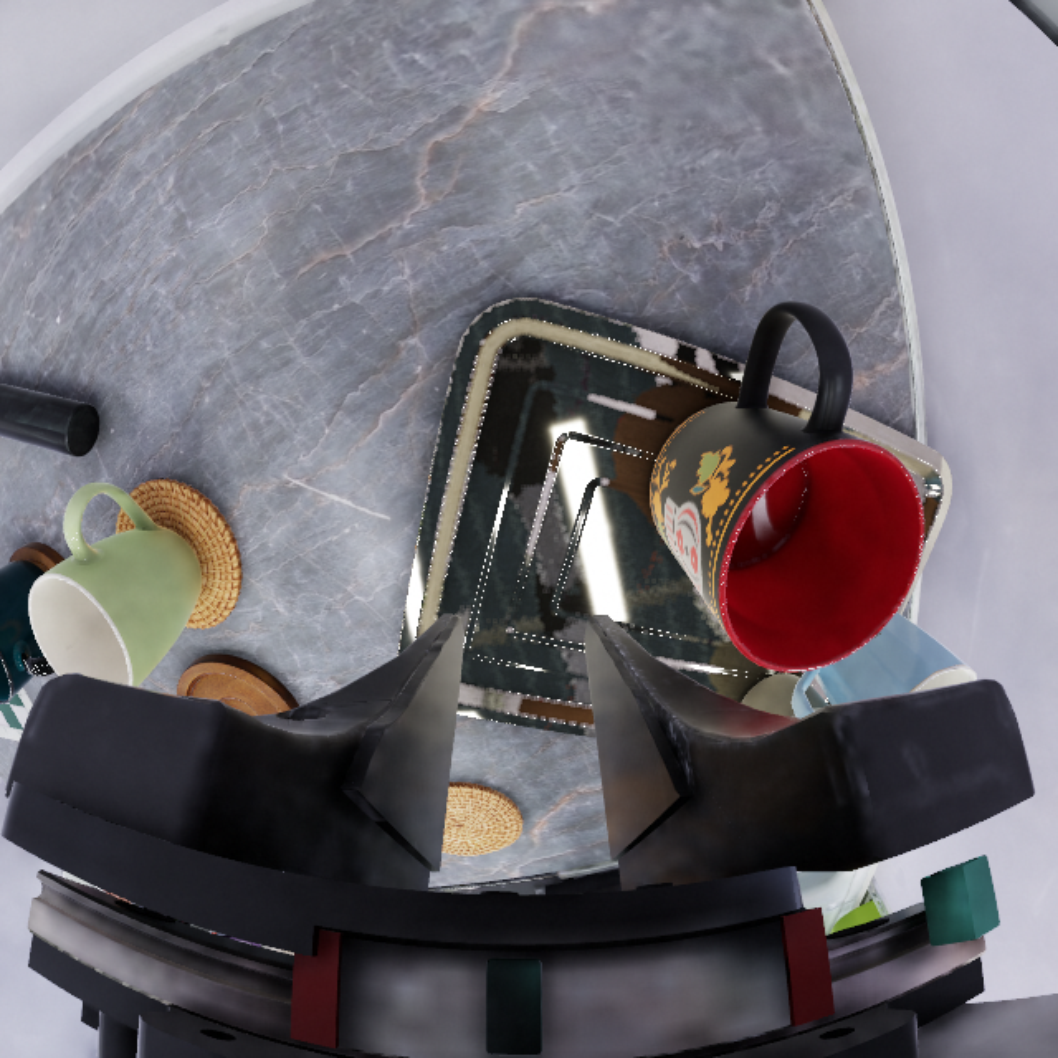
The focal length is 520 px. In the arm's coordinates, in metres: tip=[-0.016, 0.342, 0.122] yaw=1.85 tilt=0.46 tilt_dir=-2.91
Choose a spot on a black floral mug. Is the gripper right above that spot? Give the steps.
Black floral mug: at (762, 514)
Where the gripper would land: (518, 468)
Error right in the image ≈ 0.143 m
Error up in the image ≈ -0.024 m
Image right, in the arm's axes = (cos(yaw), sin(yaw)) = (cos(1.85), sin(1.85)) = (-0.276, 0.961)
Image up, in the arm's axes = (-sin(yaw), cos(yaw)) = (-0.961, -0.276)
Move = error right × image right + error up × image up = 0.143 × (-0.276, 0.961) + (-0.024) × (-0.961, -0.276) = (-0.016, 0.144) m
Goal = tip + move = (-0.016, 0.342) + (-0.016, 0.144) = (-0.032, 0.486) m
Length of the move = √((-0.016)² + 0.144²) = 0.145 m
Lined up (within 0.02 m)? 0.145 ≥ 0.02, so no
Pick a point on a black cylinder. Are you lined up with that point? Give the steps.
Black cylinder: at (52, 432)
Where the gripper would land: (518, 468)
Error right in the image ≈ -0.295 m
Error up in the image ≈ 0.047 m
Image right, in the arm's axes = (cos(yaw), sin(yaw)) = (cos(1.85), sin(1.85)) = (-0.276, 0.961)
Image up, in the arm's axes = (-sin(yaw), cos(yaw)) = (-0.961, -0.276)
Move = error right × image right + error up × image up = -0.295 × (-0.276, 0.961) + 0.047 × (-0.961, -0.276) = (0.036, -0.296) m
Goal = tip + move = (-0.016, 0.342) + (0.036, -0.296) = (0.020, 0.046) m
Length of the move = √(0.036² + (-0.296)²) = 0.298 m
Lined up (within 0.02 m)? 0.298 ≥ 0.02, so no
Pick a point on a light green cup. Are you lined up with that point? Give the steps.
Light green cup: at (126, 627)
Where the gripper would land: (518, 468)
Error right in the image ≈ -0.197 m
Error up in the image ≈ -0.048 m
Image right, in the arm's axes = (cos(yaw), sin(yaw)) = (cos(1.85), sin(1.85)) = (-0.276, 0.961)
Image up, in the arm's axes = (-sin(yaw), cos(yaw)) = (-0.961, -0.276)
Move = error right × image right + error up × image up = -0.197 × (-0.276, 0.961) + (-0.048) × (-0.961, -0.276) = (0.101, -0.176) m
Goal = tip + move = (-0.016, 0.342) + (0.101, -0.176) = (0.085, 0.166) m
Length of the move = √(0.101² + (-0.176)²) = 0.203 m
Lined up (within 0.02 m)? 0.203 ≥ 0.02, so no
